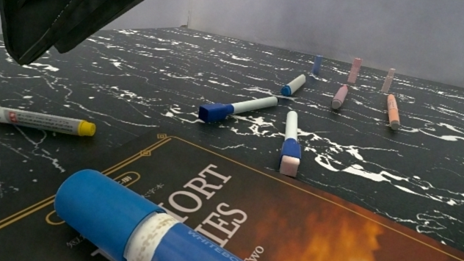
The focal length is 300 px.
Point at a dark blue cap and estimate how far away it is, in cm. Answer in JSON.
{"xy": [216, 115], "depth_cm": 25.6}
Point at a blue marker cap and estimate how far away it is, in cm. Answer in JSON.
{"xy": [291, 159], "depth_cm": 19.1}
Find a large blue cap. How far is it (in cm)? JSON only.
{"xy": [111, 217], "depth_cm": 8.2}
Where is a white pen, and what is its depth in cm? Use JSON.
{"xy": [77, 124], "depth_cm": 19.8}
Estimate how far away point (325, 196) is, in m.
0.133
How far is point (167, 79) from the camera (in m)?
0.354
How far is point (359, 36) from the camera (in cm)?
66.8
